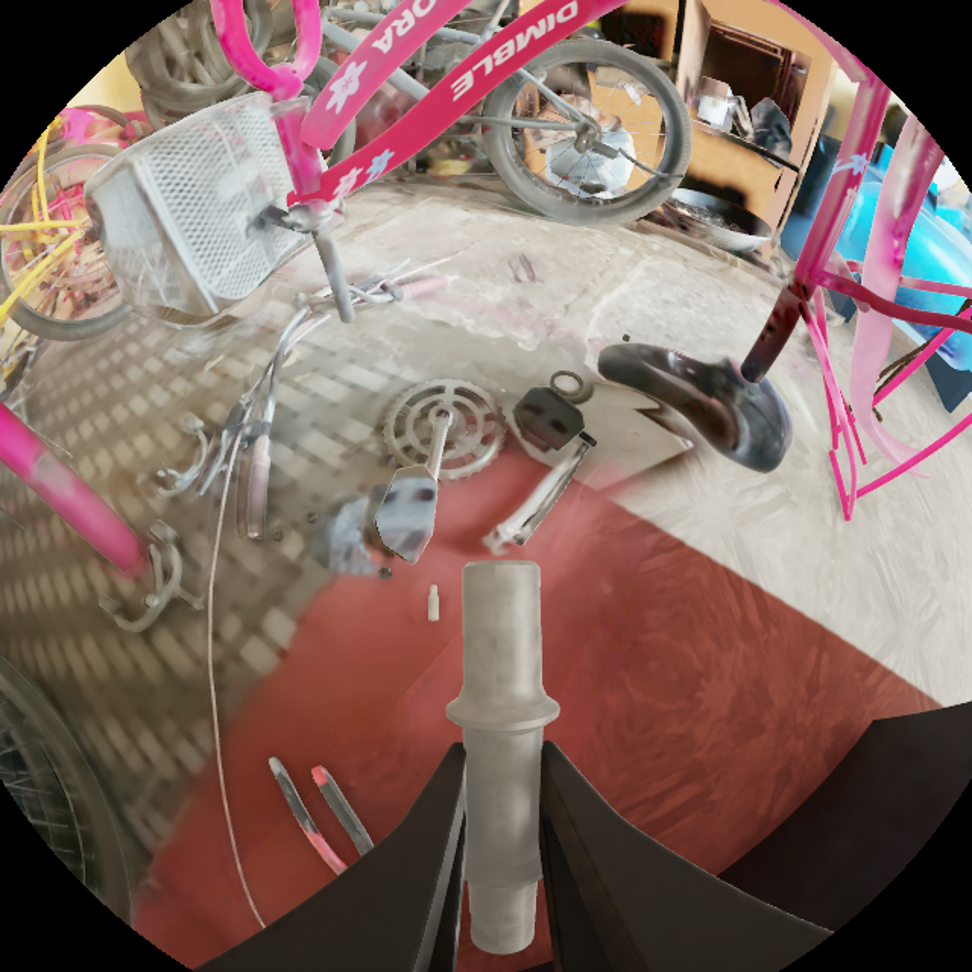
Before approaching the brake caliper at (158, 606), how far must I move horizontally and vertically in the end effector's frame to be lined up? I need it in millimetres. 368 millimetres left; 109 millimetres down
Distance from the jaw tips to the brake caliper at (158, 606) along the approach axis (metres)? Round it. roughly 0.23 metres
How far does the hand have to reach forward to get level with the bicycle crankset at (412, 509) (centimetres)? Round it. roughly 26 centimetres
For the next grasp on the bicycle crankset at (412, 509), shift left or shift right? left
